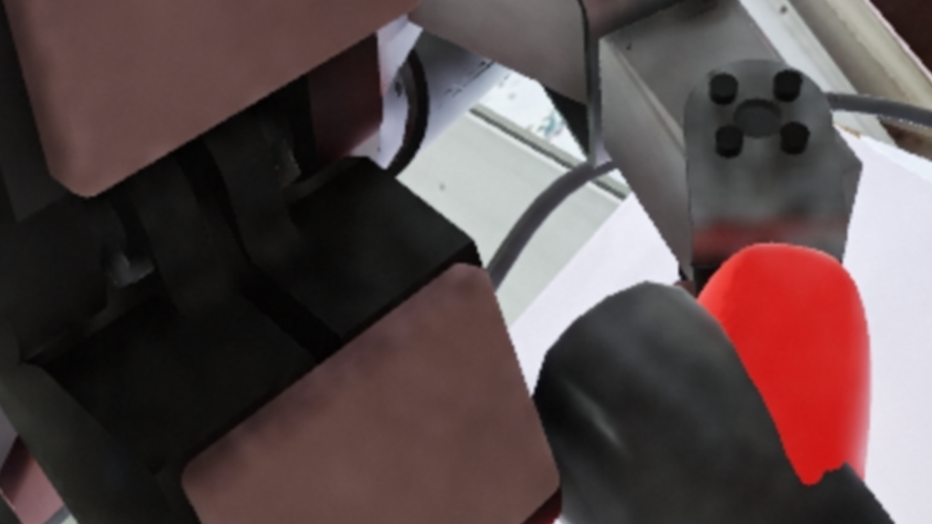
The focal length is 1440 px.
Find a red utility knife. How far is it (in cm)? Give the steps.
Pixel: (818, 316)
Opposite edges: (750, 246), (867, 450)
Size in the image = sqrt((867 - 750)^2 + (450 - 246)^2) = 235 px
Physical size: about 1.8 cm
Depth = focal length * physical size / size in the image = 1440 * 1.8 / 235 = 11.0 cm
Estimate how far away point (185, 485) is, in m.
0.08
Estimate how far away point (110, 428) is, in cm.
8.1
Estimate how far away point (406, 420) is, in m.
0.09
